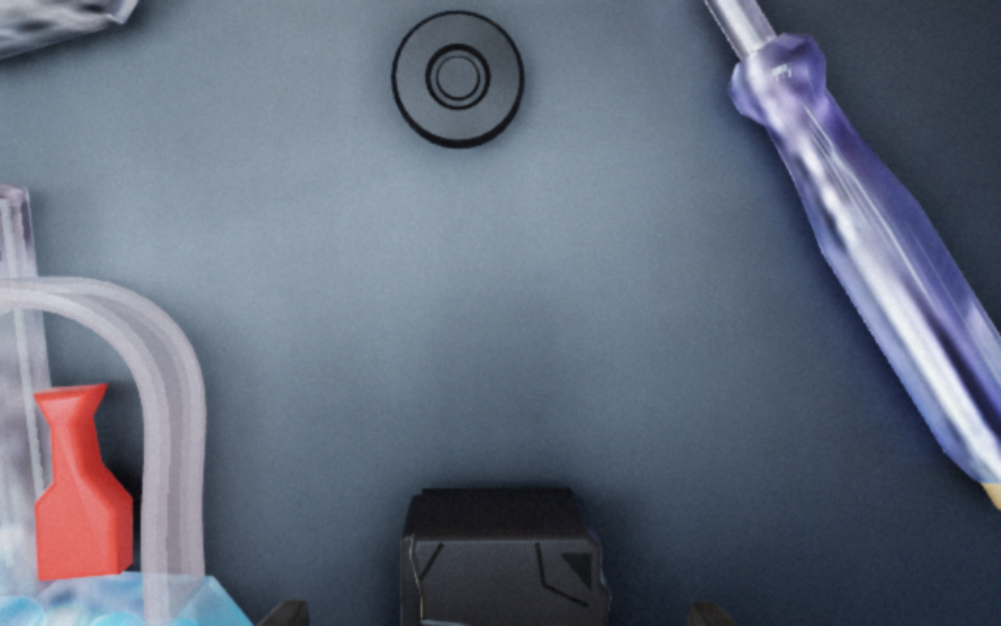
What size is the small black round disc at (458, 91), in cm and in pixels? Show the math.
Physical span ≈ 2.0 cm
Edges: (458, 11), (458, 148)
Span in pixels = 148 - 11 = 137 px
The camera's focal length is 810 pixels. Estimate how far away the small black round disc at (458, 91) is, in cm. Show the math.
Depth = focal length * physical span / span in pixels = 810 * 2.0 / 137 = 11.8 cm
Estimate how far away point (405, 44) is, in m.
0.123
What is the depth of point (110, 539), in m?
0.119
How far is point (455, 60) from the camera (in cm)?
12.3
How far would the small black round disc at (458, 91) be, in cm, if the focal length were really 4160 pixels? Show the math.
Depth = focal length * physical span / span in pixels = 4160 * 2.0 / 137 = 60.7 cm
